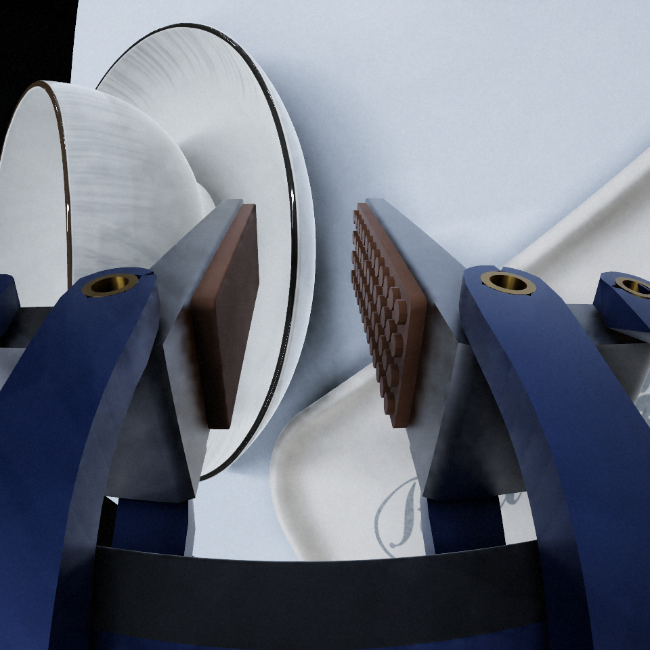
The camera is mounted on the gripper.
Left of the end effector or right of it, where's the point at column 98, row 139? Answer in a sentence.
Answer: To line up with the point at column 98, row 139, the gripper must shift left.
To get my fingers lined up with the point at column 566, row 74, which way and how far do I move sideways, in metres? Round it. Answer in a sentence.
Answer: The sideways correction needed to align the end effector with the point at column 566, row 74 is 0.07 metres to the right.
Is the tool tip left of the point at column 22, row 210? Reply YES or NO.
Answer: NO.
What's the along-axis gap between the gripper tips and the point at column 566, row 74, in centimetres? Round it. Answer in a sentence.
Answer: Ignoring sideways offset, the point at column 566, row 74 is ahead of the fingertips along the tool axis by 1 centimetre.
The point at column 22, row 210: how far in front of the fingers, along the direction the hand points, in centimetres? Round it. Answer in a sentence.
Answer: Counting only the direction the gripper points, the point at column 22, row 210 is ahead of the jaw tips by 7 centimetres.
